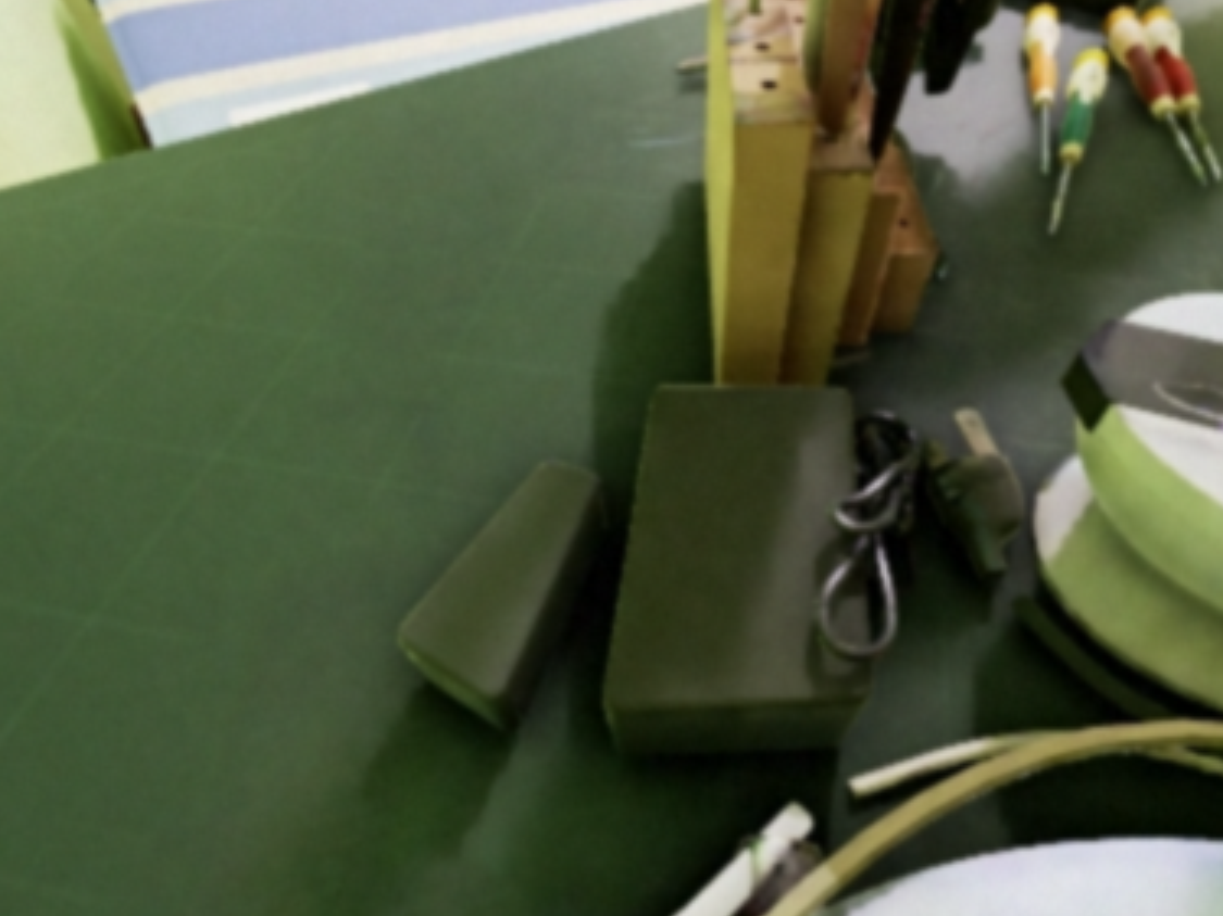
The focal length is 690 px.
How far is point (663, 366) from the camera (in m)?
0.21
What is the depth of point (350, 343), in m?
0.22
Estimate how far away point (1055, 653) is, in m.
0.16
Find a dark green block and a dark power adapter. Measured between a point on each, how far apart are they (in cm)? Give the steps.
Dark green block: pixel (546, 532), depth ≈ 15.1 cm
Dark power adapter: pixel (761, 477), depth ≈ 15.1 cm
Difference in the image plane ≈ 4.8 cm
Depth difference = 15.1 - 15.1 = 0.0 cm
Distance = √(difference in the image plane² + depth difference²) = √(4.8² + 0.0²) = 4.8 cm
